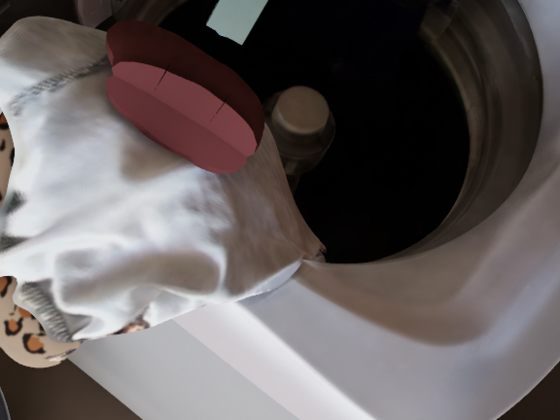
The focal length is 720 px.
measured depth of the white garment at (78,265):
46.0 cm
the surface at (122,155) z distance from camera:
46.7 cm
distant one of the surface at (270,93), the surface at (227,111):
the surface at (270,93)
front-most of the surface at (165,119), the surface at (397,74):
the surface at (165,119)
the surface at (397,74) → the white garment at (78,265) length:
80.2 cm
